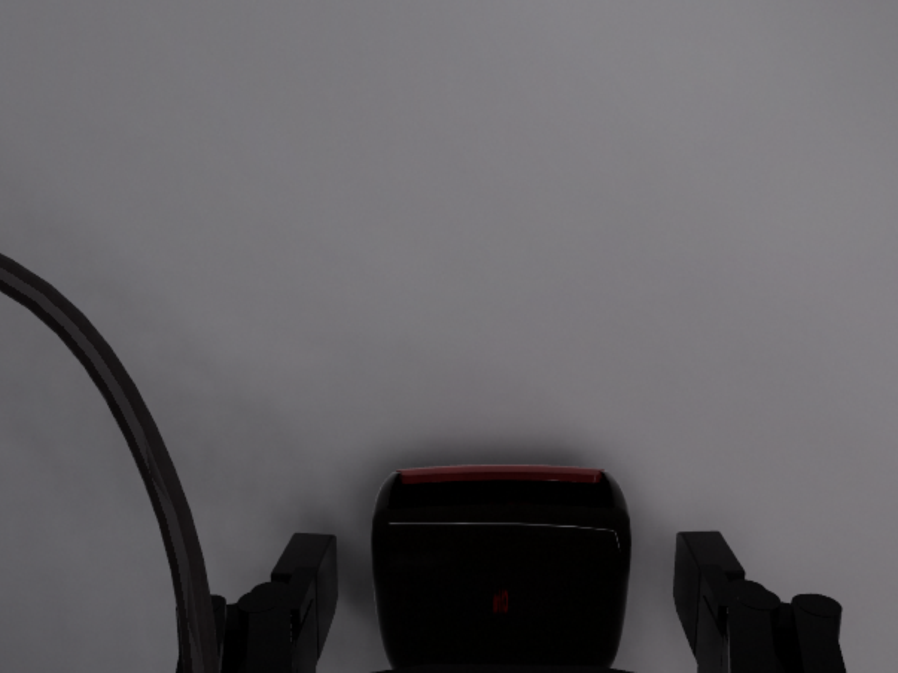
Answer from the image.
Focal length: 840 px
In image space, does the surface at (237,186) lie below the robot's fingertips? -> No
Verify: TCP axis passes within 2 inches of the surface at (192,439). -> No
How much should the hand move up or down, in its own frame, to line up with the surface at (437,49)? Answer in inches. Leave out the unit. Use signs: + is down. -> -4.1
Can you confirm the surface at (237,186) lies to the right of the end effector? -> No
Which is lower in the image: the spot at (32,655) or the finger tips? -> The spot at (32,655)
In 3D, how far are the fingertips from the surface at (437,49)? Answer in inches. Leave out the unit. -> 4.3
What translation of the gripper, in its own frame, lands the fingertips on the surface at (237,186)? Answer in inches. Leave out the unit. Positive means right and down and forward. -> -2.3, -3.0, 1.0
